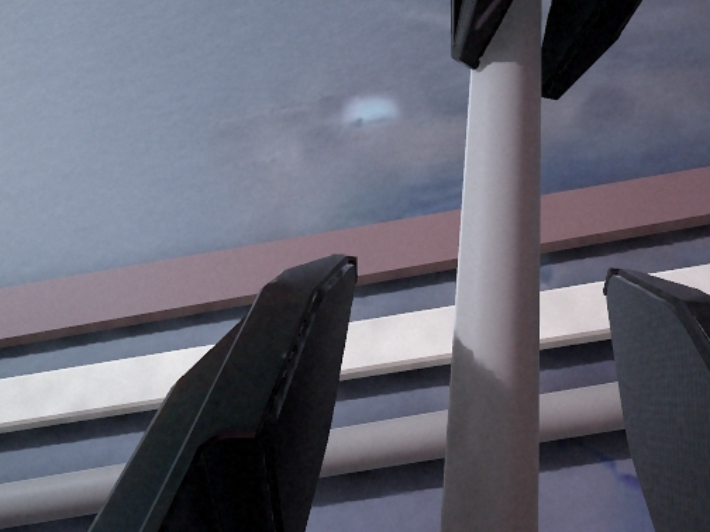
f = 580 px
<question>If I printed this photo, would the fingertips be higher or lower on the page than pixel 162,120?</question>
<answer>Lower</answer>
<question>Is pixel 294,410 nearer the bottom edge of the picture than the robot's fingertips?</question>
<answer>Yes</answer>
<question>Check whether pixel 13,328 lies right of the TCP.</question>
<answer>No</answer>
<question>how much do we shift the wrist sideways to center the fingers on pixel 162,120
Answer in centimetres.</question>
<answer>16.1 centimetres left</answer>
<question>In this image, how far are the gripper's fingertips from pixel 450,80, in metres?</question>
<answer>0.196 metres</answer>
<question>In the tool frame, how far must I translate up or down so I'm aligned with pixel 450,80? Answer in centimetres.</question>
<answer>1.3 centimetres down</answer>
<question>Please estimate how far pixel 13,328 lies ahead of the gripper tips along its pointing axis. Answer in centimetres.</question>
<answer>9.6 centimetres</answer>
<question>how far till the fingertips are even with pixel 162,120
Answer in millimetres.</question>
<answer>194 millimetres</answer>
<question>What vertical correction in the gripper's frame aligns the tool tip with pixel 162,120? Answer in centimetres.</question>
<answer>3.5 centimetres down</answer>
